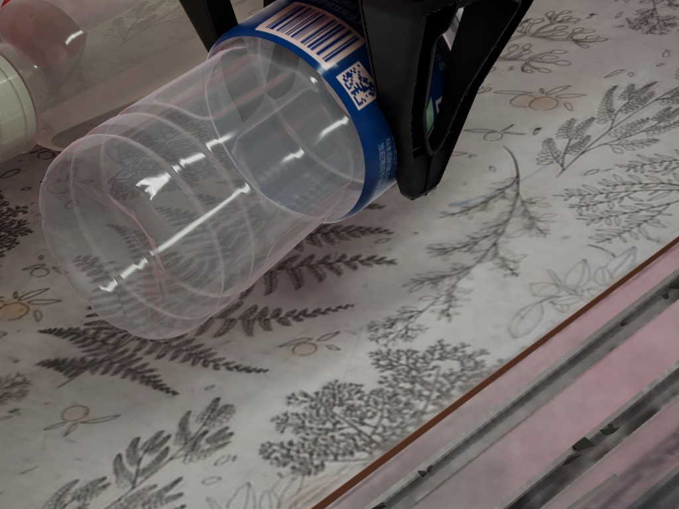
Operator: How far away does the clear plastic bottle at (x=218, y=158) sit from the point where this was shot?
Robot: 70.8 centimetres
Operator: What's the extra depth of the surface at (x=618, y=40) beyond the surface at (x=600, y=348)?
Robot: 17.4 centimetres
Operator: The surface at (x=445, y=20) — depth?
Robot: 71.8 centimetres
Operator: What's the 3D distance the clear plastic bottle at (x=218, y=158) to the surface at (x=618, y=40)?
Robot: 29.8 centimetres
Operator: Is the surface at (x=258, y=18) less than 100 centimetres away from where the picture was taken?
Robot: Yes
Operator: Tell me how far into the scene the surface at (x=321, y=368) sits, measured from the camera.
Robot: 78.6 centimetres
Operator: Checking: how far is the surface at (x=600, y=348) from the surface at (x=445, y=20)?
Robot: 13.0 centimetres
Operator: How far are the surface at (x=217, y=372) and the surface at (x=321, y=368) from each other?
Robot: 3.2 centimetres
